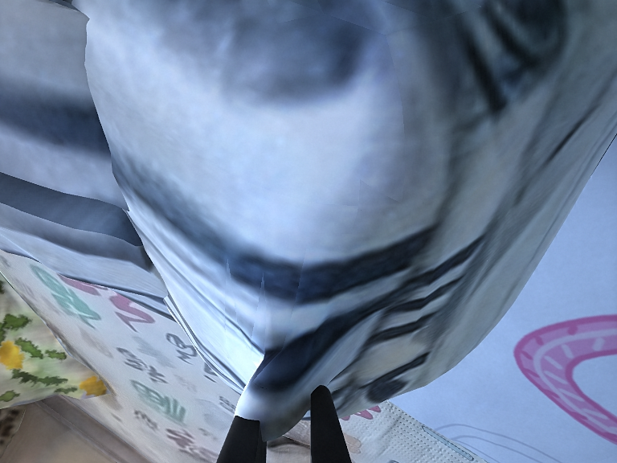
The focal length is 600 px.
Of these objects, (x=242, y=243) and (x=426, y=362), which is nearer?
(x=242, y=243)

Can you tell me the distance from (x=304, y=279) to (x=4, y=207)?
3.15 inches

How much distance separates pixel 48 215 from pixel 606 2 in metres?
0.114

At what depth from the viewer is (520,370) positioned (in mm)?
423

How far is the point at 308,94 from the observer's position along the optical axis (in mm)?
75

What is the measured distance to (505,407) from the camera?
1.569 feet

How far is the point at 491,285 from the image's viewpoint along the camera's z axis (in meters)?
0.150

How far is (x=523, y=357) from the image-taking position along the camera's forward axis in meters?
0.409

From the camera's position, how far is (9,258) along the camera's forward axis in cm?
96.5

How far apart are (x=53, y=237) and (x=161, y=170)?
56mm

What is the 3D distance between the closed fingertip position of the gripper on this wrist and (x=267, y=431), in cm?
1.3

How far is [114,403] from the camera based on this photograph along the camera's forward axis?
138.3cm

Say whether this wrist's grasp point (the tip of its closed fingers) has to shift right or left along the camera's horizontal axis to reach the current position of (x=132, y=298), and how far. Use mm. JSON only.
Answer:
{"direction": "left", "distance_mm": 49}

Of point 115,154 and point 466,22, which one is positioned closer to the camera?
point 466,22

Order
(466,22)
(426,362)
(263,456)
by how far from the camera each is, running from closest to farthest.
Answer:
(466,22), (263,456), (426,362)

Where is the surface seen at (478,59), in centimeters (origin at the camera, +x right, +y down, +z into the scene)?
(2.1, -2.1, 7.3)

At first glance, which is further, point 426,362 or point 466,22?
point 426,362

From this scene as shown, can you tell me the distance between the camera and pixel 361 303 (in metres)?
0.105

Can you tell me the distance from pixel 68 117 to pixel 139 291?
68mm

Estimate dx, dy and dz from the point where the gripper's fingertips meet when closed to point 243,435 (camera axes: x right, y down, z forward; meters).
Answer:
(-0.007, 0.001, -0.018)

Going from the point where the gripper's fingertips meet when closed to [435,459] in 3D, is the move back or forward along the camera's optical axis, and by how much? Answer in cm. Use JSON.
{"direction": "forward", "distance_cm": 52.4}

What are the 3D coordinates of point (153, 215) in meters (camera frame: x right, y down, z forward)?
(-0.028, -0.003, 0.108)

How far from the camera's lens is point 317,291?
0.096 m

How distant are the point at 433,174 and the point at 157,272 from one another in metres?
0.083

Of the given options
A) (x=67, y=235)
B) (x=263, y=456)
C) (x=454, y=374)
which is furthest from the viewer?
(x=454, y=374)

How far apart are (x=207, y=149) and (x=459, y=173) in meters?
0.035

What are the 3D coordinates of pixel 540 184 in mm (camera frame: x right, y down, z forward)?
(43, -9, 111)
